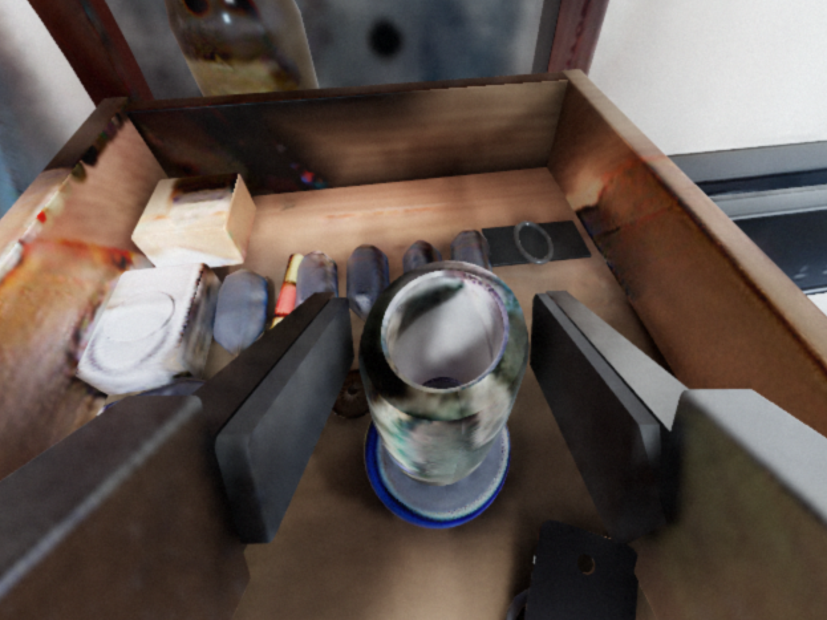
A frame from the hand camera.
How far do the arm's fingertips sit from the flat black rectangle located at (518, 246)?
About 11.5 centimetres straight-line.
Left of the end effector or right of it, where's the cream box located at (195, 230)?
Left, judging by the image.
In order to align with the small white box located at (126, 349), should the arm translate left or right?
Left for the small white box located at (126, 349).
